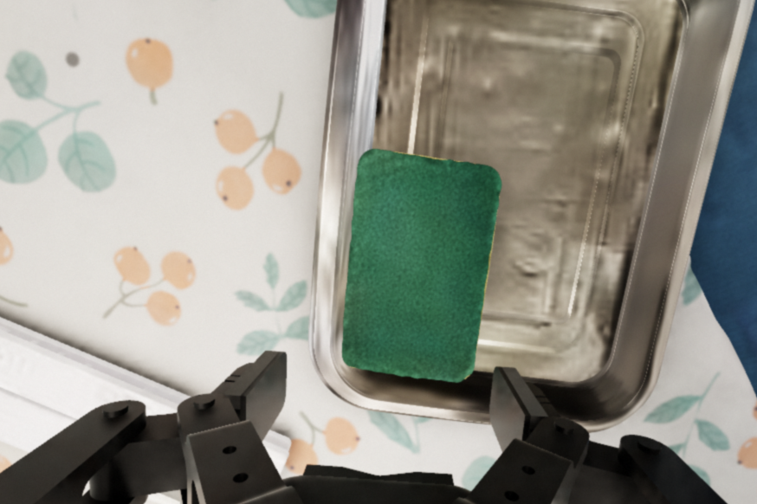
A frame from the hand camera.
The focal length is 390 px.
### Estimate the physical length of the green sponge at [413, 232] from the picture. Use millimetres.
106

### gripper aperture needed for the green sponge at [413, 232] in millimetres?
67

